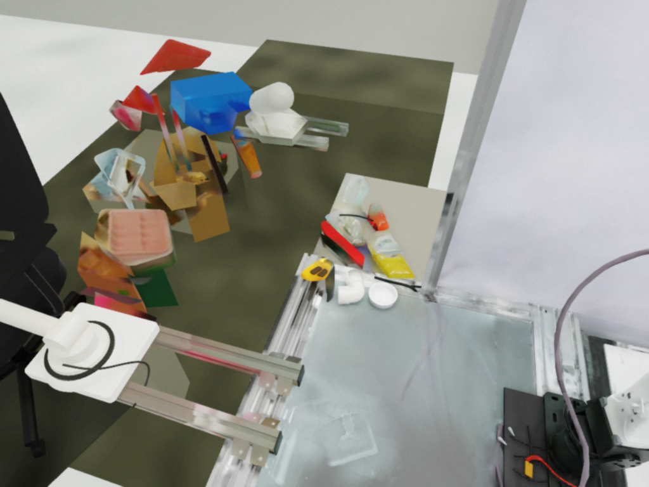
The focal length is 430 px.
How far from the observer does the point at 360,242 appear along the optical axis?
1.015m

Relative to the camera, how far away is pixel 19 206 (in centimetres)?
124.9

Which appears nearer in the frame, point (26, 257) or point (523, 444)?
point (523, 444)

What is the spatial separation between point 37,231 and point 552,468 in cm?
126.5

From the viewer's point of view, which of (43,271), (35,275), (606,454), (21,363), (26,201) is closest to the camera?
(606,454)

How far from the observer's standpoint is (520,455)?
2.279 ft

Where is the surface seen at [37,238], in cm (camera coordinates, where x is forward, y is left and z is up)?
(111.8, 74.5, 1.2)

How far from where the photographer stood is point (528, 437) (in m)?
0.711

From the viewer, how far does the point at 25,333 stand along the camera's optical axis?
121.1 centimetres

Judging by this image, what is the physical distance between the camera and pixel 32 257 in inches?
43.00

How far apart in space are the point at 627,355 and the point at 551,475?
0.307 m

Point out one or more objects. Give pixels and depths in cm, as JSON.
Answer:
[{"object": "small white dish", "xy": [383, 295], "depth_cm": 91.1}, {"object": "white pipe elbow", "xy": [356, 290], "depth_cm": 88.4}]

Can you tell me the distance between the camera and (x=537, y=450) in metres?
0.700

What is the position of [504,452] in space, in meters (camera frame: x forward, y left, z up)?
(0.698, -0.292, -0.338)

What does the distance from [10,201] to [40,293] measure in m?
0.278

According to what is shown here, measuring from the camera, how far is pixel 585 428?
2.123 feet

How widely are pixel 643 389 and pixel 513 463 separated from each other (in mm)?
252

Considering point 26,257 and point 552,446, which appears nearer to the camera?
point 552,446
